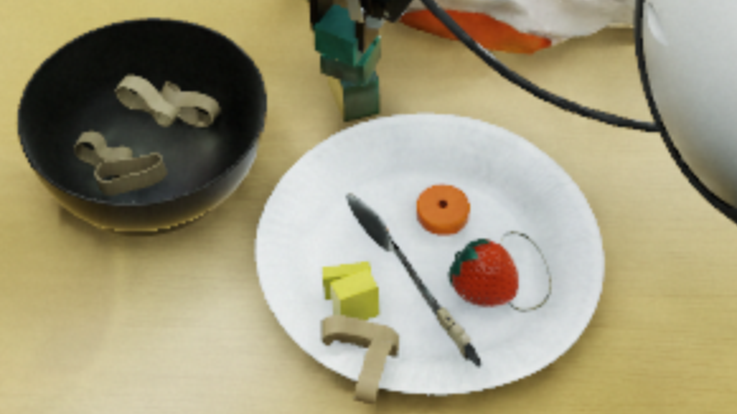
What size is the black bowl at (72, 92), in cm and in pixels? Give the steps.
Real size ≈ 16.8 cm
Edge pixels: (18, 126), (263, 126)
Apparent size = 263 - 18 = 245 px
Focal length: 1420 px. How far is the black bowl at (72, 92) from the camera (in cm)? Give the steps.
Depth = focal length * real size / apparent size = 1420 * 16.8 / 245 = 97.4 cm
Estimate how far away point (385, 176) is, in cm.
98.8
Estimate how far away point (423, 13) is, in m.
1.077
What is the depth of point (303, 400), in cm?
87.2
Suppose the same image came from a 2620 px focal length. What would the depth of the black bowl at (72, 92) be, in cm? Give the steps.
Depth = focal length * real size / apparent size = 2620 * 16.8 / 245 = 179.7 cm
